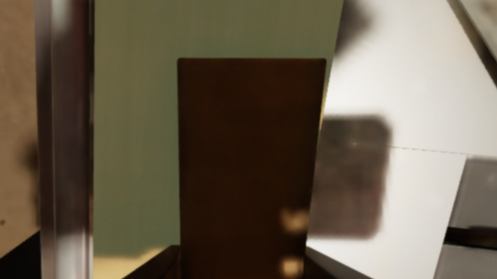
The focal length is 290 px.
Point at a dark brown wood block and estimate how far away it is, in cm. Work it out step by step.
Location: (254, 110)
Edge pixels: (179, 196), (311, 196)
Size in pixels = 311 - 179 = 132 px
Physical size: about 4.1 cm
Distance = focal length * physical size / size in pixels = 290 * 4.1 / 132 = 9.0 cm
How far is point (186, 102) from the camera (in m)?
0.085
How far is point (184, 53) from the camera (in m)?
0.120
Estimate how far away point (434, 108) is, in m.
0.141
